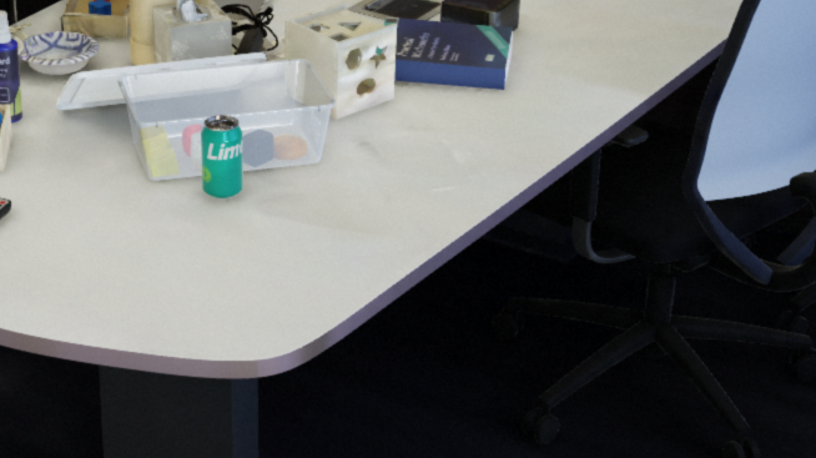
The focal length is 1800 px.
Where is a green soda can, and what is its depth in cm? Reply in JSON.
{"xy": [216, 170], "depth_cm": 279.0}
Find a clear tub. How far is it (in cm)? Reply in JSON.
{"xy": [275, 96], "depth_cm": 303.7}
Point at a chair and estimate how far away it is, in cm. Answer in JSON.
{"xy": [740, 131], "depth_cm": 323.5}
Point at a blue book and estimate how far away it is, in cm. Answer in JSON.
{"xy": [434, 64], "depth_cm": 320.8}
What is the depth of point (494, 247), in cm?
425.6
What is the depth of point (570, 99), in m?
3.183
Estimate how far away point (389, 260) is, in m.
2.660
